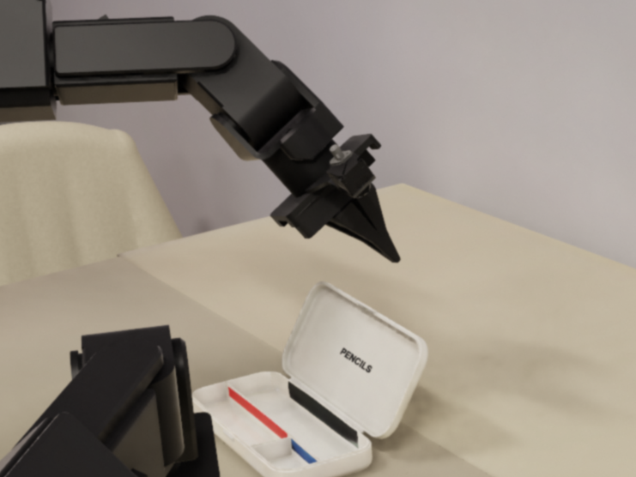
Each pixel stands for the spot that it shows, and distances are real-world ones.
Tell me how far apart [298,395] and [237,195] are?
1.292 metres

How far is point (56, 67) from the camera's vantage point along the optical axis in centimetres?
136.0

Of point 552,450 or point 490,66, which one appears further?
point 490,66

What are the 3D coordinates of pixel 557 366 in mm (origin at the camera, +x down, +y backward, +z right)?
(115, -1495, 214)

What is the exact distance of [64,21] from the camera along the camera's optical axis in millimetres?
1377

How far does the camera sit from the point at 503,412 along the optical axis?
1.412 metres

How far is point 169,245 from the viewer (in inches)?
76.27

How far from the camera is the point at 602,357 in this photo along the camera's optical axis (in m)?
1.506

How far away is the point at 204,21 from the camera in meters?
1.376

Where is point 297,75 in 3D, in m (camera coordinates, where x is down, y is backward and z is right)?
(-0.239, -2.438, -0.030)

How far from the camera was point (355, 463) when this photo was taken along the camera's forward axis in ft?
4.331

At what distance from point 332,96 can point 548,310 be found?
80.2 centimetres

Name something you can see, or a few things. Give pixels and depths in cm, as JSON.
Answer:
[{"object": "white pencil case", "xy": [378, 377], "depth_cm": 137.4}]

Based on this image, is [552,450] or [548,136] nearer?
[552,450]

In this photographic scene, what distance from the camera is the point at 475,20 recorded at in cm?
199.5

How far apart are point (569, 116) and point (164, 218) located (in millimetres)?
988

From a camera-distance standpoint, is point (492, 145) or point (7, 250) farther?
point (7, 250)

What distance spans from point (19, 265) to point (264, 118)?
4.210ft
